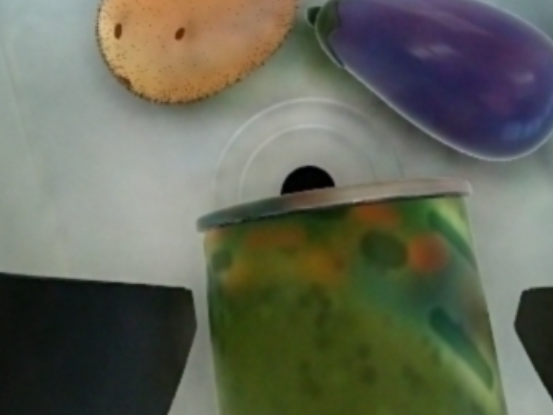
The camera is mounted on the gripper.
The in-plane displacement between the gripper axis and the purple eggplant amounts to 30 mm to the right and 51 mm up.
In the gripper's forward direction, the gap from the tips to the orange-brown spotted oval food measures 41 mm.
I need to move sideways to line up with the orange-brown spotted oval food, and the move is 49 mm to the left.
